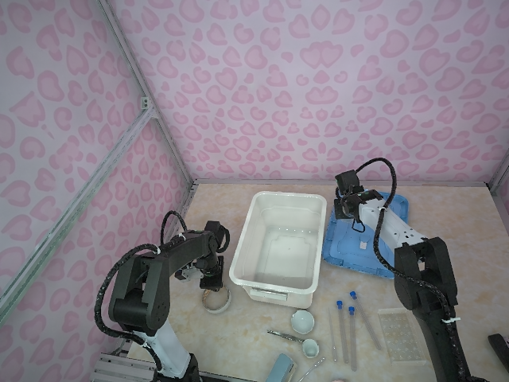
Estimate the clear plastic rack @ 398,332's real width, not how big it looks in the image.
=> ~8.1cm.
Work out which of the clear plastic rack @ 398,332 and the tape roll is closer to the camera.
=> The clear plastic rack.
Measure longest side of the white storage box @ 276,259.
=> ~33.8cm.
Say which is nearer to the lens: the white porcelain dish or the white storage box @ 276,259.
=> The white porcelain dish.
